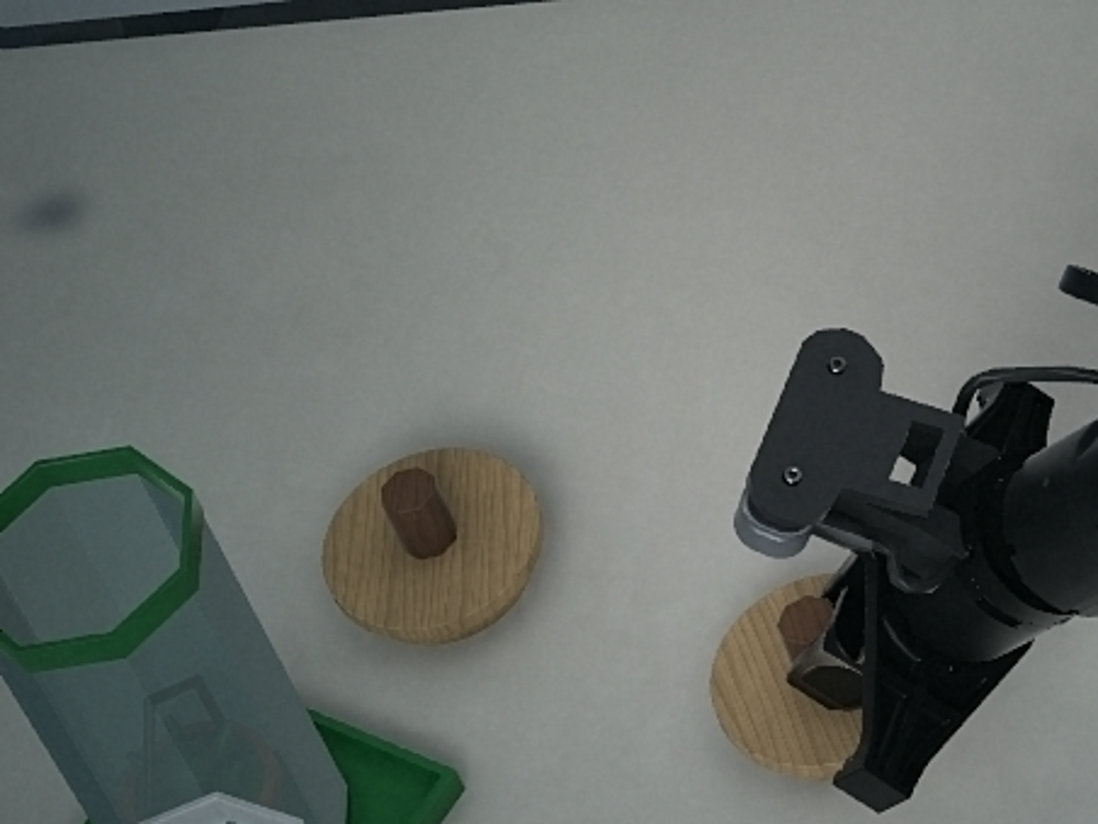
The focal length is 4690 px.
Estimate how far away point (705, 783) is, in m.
1.633
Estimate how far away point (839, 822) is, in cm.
161.0
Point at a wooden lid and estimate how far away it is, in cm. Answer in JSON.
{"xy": [443, 569], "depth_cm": 169.1}
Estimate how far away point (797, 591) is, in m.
1.645
